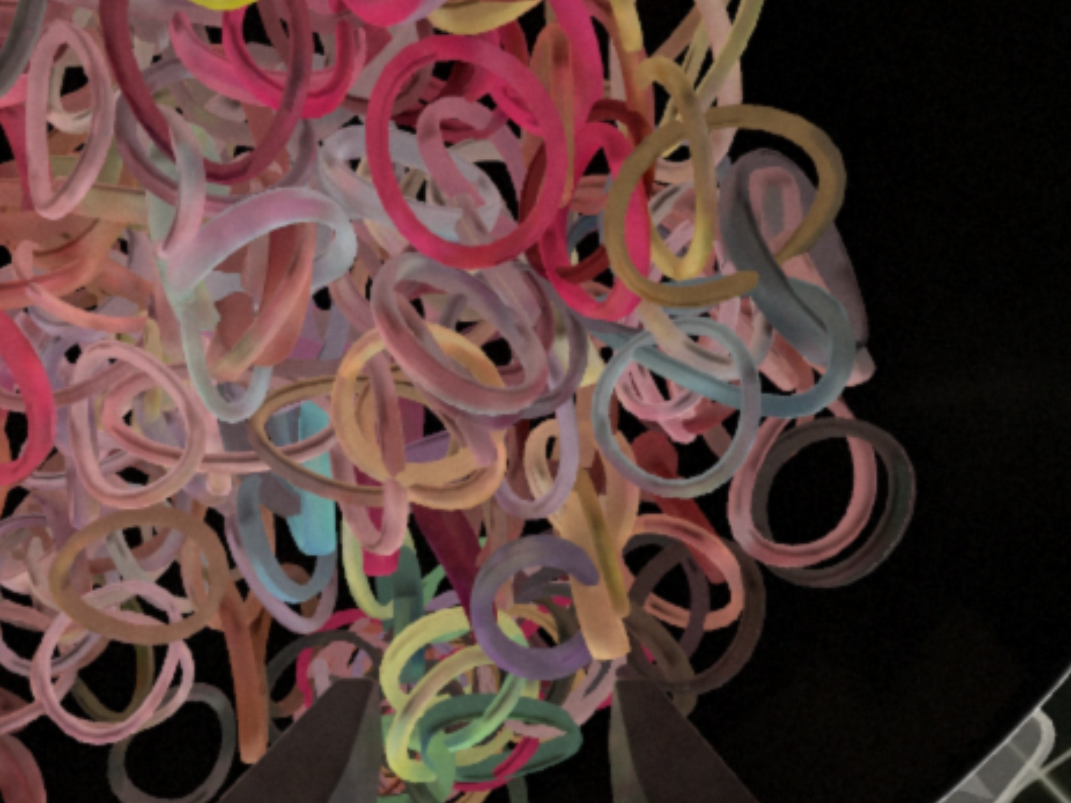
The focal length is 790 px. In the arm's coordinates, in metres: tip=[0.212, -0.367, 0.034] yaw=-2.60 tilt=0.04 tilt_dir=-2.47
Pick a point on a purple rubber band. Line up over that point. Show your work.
Purple rubber band: at (551, 544)
Going straight down, the gripper lands at: (493, 581)
Gap right in the picture: about 0.007 m
Gap up in the picture: about 0.011 m
Picture right, in the arm's axes = (cos(yaw), sin(yaw)) = (cos(-2.60), sin(-2.60)) = (-0.857, -0.516)
Picture up, in the arm's axes = (-sin(yaw), cos(yaw)) = (0.516, -0.857)
Move = gap right * picture right + gap up * picture up = 0.007 * (-0.857, -0.516) + 0.011 * (0.516, -0.857) = (0.000, -0.013) m
Goal = tip + move = (0.212, -0.367) + (0.000, -0.013) = (0.212, -0.380) m
Length of the move = sqrt(0.000^2 + (-0.013)^2) = 0.013 m
Lined up before moving (within 0.02 m)? 0.013 < 0.02, so yes
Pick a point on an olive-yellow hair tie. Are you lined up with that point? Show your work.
Olive-yellow hair tie: at (658, 140)
Going straight down, the gripper lands at: (493, 581)
Gap right in the picture: about 0.017 m
Gap up in the picture: about 0.057 m
Picture right, in the arm's axes = (cos(yaw), sin(yaw)) = (cos(-2.60), sin(-2.60)) = (-0.857, -0.516)
Picture up, in the arm's axes = (-sin(yaw), cos(yaw)) = (0.516, -0.857)
Move = gap right * picture right + gap up * picture up = 0.017 * (-0.857, -0.516) + 0.057 * (0.516, -0.857) = (0.015, -0.058) m
Goal = tip + move = (0.212, -0.367) + (0.015, -0.058) = (0.227, -0.425) m
Length of the move = sqrt(0.015^2 + (-0.058)^2) = 0.060 m
Lined up (within 0.02 m)? 0.060 >= 0.02, so no
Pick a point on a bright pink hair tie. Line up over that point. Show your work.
Bright pink hair tie: at (375, 135)
Going straight down, the gripper lands at: (493, 581)
Gap right in the picture: about -0.011 m
Gap up in the picture: about 0.057 m
Picture right, in the arm's axes = (cos(yaw), sin(yaw)) = (cos(-2.60), sin(-2.60)) = (-0.857, -0.516)
Picture up, in the arm's axes = (-sin(yaw), cos(yaw)) = (0.516, -0.857)
Move = gap right * picture right + gap up * picture up = -0.011 * (-0.857, -0.516) + 0.057 * (0.516, -0.857) = (0.039, -0.043) m
Goal = tip + move = (0.212, -0.367) + (0.039, -0.043) = (0.251, -0.410) m
Length of the move = sqrt(0.039^2 + (-0.043)^2) = 0.058 m
Lined up before moving (within 0.02 m)? 0.058 >= 0.02, so no
